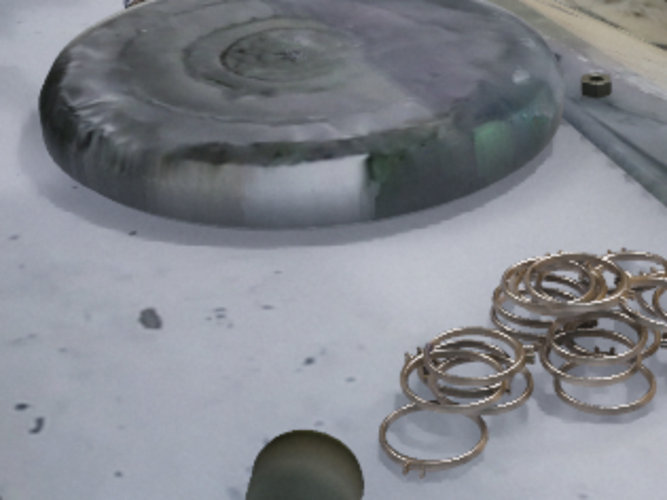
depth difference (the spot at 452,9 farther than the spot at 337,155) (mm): 72
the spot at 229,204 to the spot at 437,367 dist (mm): 75
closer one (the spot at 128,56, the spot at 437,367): spot at 437,367
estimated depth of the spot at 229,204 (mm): 353
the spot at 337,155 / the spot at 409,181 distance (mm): 17
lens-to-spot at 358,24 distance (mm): 420
